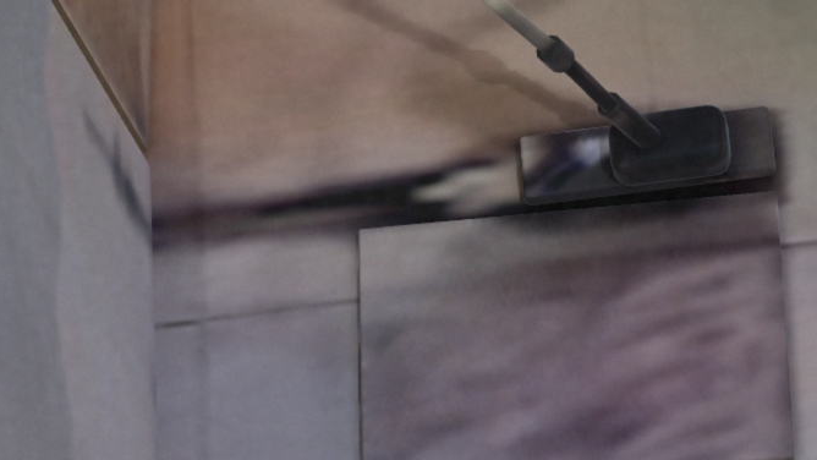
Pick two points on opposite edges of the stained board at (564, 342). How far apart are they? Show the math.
True size: about 35.9 cm
Opposite edges: (361, 359), (786, 325)
Size in the image = sqrt((786 - 361)^2 + (359 - 325)^2) = 426 px
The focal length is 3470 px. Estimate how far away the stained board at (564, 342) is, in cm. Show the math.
Distance = focal length * true size / size in the image = 3470 * 35.9 / 426 = 292.4 cm
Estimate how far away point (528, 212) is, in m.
2.979
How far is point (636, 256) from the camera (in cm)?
293.4
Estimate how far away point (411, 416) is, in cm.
291.8
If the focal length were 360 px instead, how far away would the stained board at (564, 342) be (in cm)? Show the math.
Distance = focal length * true size / size in the image = 360 * 35.9 / 426 = 30.3 cm
